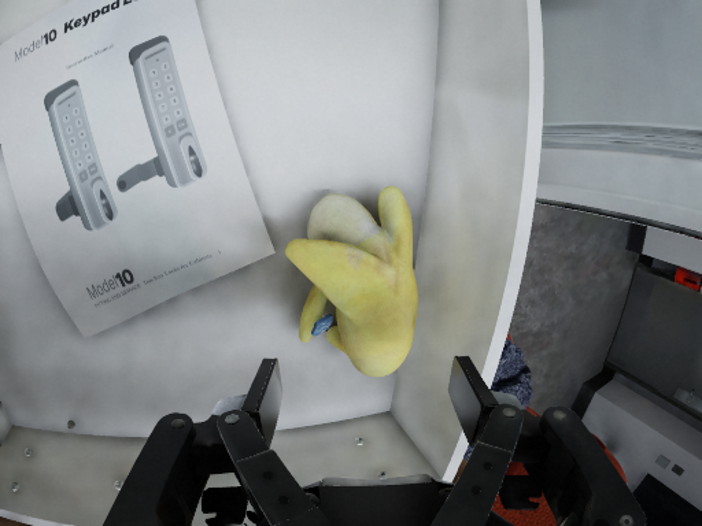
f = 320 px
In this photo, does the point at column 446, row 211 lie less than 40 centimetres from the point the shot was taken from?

yes

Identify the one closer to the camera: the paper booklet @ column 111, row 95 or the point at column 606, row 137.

the paper booklet @ column 111, row 95

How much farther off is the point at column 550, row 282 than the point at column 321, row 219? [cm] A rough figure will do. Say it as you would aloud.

one hundred thirty-two centimetres

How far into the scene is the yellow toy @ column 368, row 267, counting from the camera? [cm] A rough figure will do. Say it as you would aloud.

seventeen centimetres

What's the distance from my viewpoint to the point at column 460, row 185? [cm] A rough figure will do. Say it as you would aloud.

twenty centimetres

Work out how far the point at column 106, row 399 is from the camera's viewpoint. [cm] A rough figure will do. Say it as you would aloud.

eighteen centimetres

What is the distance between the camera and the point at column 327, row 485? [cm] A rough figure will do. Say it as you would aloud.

seven centimetres

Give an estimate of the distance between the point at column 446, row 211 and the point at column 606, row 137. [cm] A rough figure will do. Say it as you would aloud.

sixteen centimetres

